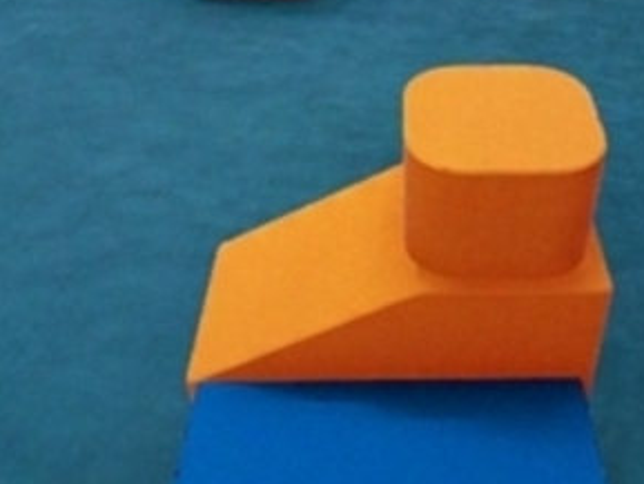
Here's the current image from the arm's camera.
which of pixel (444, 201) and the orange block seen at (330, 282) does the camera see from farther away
It would be the orange block seen at (330, 282).
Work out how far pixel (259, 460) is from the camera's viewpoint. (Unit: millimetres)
I'd estimate 118 mm.
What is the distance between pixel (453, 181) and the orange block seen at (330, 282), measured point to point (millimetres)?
About 31 mm apart.
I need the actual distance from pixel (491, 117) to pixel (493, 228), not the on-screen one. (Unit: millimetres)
Estimated: 16 mm.
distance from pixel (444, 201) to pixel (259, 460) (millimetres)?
Somewhere around 45 mm.
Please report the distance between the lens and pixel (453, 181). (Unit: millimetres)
It's about 103 mm away.
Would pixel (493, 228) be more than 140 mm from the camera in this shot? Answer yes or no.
No
